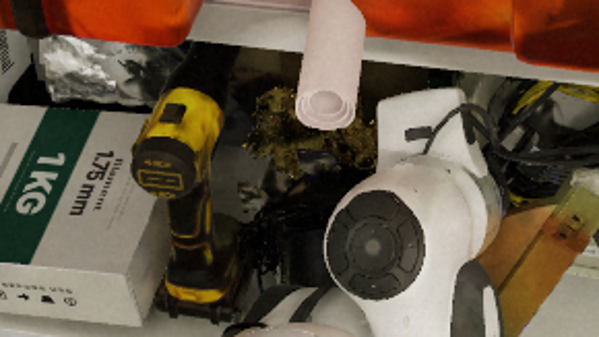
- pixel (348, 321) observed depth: 1.25 metres
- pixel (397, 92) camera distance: 1.69 metres
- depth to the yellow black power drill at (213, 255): 1.62 metres
